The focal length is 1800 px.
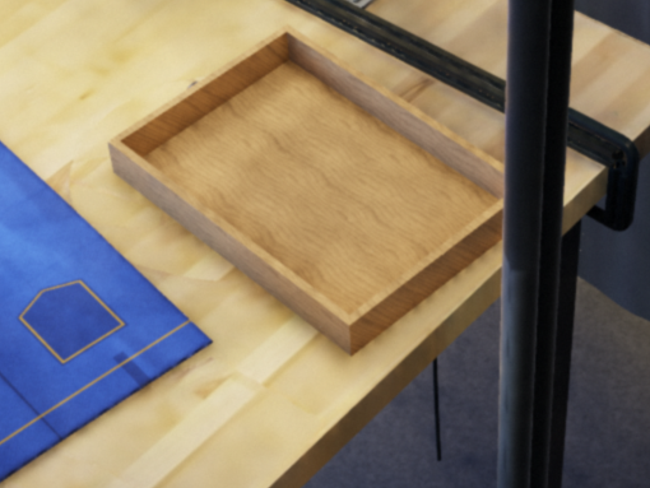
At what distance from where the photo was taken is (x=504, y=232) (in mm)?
1059

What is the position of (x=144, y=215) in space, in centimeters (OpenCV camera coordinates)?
(-15.8, -2.5, 157.7)

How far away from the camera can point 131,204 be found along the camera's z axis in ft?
5.21

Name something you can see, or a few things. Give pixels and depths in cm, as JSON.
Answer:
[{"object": "box", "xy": [272, 133], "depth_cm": 163.4}]

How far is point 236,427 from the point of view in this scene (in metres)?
1.41

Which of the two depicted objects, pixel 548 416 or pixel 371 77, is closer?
pixel 548 416

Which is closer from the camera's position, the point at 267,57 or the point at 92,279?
the point at 92,279

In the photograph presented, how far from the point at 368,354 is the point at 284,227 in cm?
15.8

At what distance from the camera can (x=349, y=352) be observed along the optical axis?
1453 millimetres

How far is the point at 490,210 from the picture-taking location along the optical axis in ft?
4.94

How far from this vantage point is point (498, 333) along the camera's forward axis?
98.61 inches

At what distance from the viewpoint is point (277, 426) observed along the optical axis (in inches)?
55.62

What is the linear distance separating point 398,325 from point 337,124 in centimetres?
24.3

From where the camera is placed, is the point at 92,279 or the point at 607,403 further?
the point at 607,403

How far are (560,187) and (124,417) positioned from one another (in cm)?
50.8

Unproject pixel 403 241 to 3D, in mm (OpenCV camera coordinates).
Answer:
(67, -2, 1534)

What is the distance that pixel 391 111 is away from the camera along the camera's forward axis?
1614mm

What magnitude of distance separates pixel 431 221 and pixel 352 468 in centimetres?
87.3
